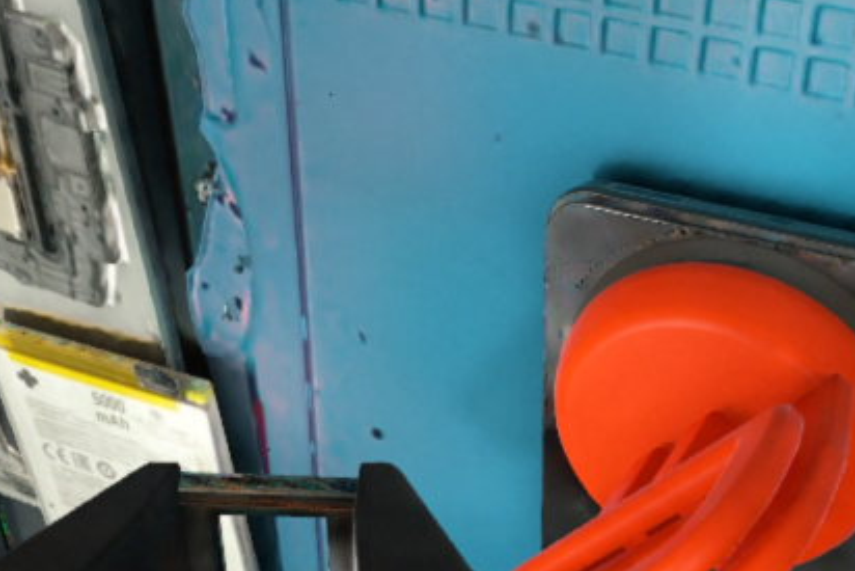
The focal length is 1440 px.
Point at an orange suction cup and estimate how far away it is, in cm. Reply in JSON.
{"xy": [727, 420], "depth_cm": 22.1}
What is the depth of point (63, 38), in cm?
27.1
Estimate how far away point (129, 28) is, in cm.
27.8
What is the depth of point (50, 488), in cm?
36.0
